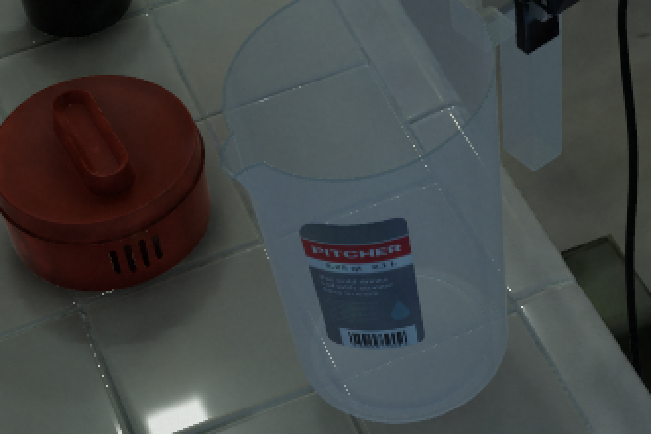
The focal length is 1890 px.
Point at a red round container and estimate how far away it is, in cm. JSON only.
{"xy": [61, 199], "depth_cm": 106.2}
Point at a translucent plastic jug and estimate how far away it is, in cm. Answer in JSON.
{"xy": [349, 61], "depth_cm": 95.6}
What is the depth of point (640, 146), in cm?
239.8
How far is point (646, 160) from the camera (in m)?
2.381
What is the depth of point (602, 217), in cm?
231.9
